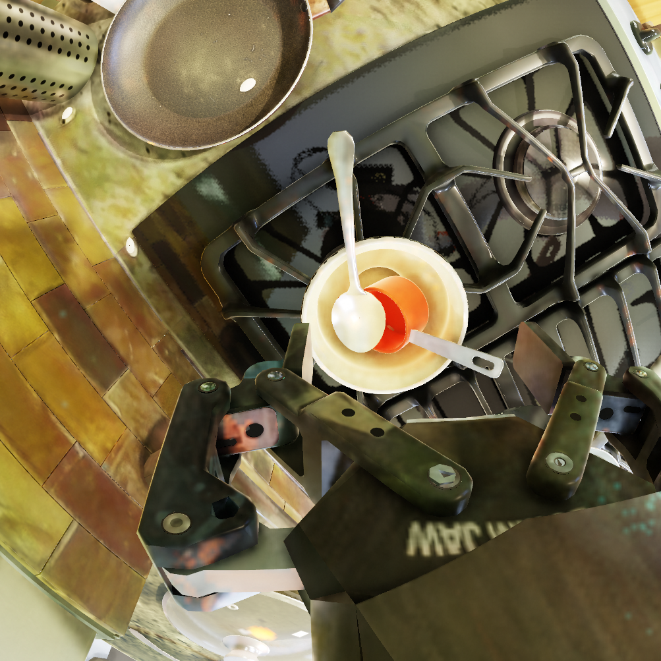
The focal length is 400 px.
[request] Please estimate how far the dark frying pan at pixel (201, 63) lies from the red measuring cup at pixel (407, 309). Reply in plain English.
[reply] Looks like 0.296 m.
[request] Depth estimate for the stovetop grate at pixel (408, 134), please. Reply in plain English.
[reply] Roughly 0.305 m from the viewpoint.
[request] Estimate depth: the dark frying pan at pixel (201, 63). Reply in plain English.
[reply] I'd estimate 0.306 m.
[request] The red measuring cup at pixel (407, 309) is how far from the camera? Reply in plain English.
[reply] Maybe 0.278 m.
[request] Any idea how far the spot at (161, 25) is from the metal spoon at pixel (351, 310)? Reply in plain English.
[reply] Close to 0.336 m.
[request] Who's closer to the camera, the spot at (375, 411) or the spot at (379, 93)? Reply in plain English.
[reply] It looks like the spot at (379, 93) is nearer.
